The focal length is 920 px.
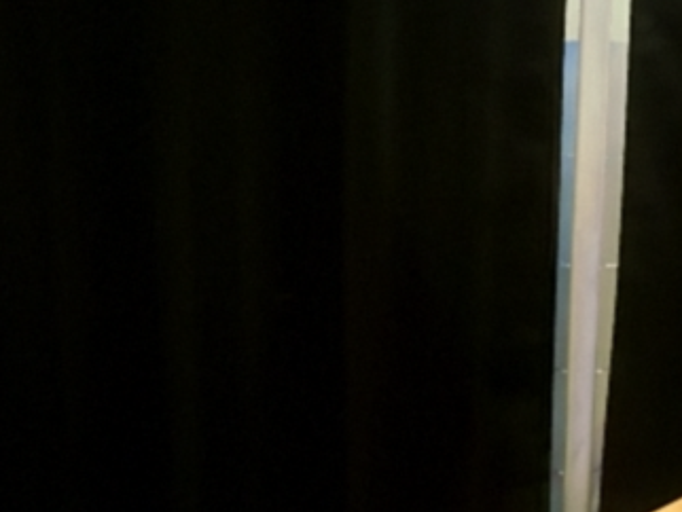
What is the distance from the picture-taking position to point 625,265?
33.61 inches

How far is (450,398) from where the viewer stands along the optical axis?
2.706 ft

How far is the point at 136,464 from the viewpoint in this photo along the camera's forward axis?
0.659m

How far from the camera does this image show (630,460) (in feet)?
2.670

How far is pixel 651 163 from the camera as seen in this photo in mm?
849

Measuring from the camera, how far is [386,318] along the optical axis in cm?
79.3

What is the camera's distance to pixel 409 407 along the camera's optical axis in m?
0.814

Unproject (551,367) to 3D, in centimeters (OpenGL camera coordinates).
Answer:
(20.7, -10.9, -87.3)

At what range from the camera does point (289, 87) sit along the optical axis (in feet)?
2.251

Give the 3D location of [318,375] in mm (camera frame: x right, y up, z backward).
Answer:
(-16, -97, -744)

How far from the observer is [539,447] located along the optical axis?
88.2 cm

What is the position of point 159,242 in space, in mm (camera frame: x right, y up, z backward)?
(-120, 8, -647)
